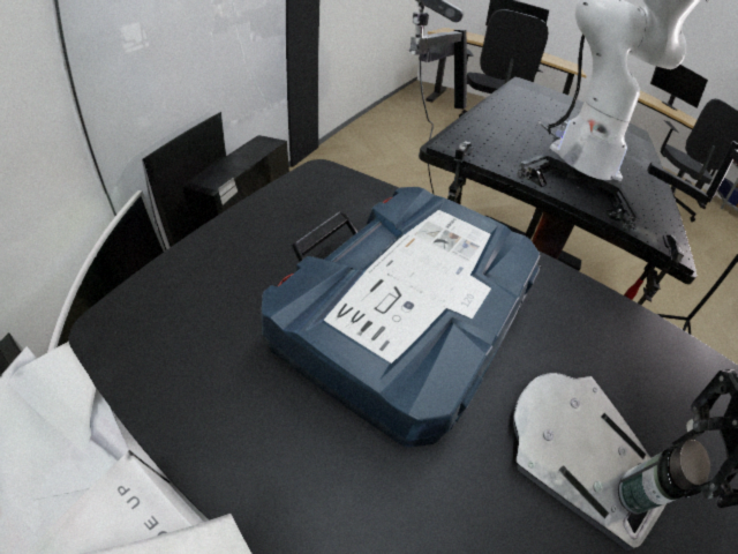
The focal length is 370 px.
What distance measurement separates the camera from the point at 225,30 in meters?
1.28

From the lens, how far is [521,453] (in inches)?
15.06

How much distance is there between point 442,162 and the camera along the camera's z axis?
2.494 ft

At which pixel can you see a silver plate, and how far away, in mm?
(551,451), 382 mm

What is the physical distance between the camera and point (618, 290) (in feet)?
5.55

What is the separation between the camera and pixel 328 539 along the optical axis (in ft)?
1.06

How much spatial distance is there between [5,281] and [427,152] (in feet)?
4.39

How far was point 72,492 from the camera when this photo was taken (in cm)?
31.7

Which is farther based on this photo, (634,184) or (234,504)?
(634,184)

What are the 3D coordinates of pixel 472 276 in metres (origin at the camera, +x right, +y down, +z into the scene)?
(0.141, -0.001, 0.489)

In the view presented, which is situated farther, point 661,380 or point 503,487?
point 661,380

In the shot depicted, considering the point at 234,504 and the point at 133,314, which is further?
the point at 133,314

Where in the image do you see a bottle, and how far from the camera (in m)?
(644, 478), 0.296 m

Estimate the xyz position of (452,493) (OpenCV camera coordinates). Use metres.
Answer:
(0.096, 0.249, 0.368)

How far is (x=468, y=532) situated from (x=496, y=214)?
1.95 meters

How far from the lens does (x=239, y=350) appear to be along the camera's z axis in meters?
0.48

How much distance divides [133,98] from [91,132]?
0.20 m

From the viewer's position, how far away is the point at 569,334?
0.54 m

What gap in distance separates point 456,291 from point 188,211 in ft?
4.43

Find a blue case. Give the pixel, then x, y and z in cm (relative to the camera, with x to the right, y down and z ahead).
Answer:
(449,287), at (10.4, 1.4, 47.2)
